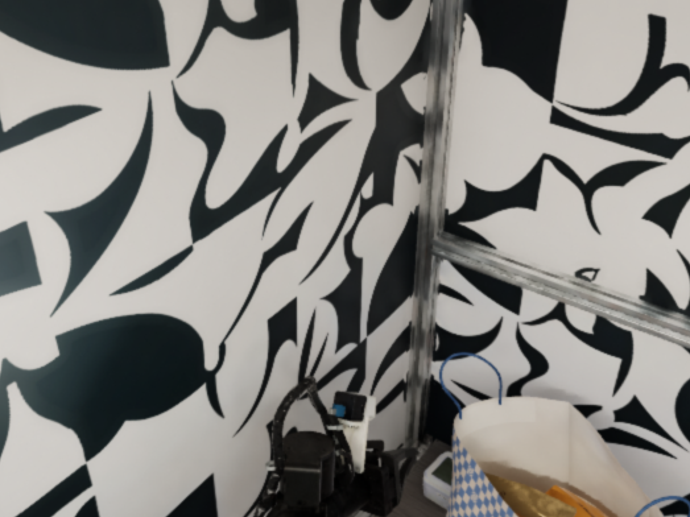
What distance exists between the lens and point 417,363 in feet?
4.640

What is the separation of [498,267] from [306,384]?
45.0 centimetres

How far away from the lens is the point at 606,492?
118.4cm

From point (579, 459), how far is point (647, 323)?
0.235 meters

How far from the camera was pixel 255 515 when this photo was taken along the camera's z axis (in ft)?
2.902

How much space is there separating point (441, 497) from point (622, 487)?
303mm

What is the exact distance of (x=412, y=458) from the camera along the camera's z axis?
3.425ft

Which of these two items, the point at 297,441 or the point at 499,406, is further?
the point at 499,406

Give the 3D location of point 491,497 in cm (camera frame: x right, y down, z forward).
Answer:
(18.5, 30.2, 103.5)

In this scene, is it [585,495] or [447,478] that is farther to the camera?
[447,478]

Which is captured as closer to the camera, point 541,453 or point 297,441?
point 297,441

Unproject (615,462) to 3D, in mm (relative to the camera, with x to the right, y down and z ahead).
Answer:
(362, 273, 1092)

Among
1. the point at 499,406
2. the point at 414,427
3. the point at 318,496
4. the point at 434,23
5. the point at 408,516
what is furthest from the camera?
the point at 414,427

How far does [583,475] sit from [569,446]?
51 mm

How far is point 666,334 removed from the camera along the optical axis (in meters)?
1.086

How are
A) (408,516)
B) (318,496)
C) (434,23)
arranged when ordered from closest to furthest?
(318,496) → (434,23) → (408,516)

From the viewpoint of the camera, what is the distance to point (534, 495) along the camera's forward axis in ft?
3.582

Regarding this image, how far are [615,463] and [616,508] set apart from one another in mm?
122

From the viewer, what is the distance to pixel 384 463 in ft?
3.258

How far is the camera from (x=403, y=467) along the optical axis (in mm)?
1038

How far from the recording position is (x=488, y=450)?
3.979 feet

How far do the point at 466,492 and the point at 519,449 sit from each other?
172 mm

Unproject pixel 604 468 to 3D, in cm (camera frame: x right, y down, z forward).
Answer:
(36.6, 29.6, 114.9)
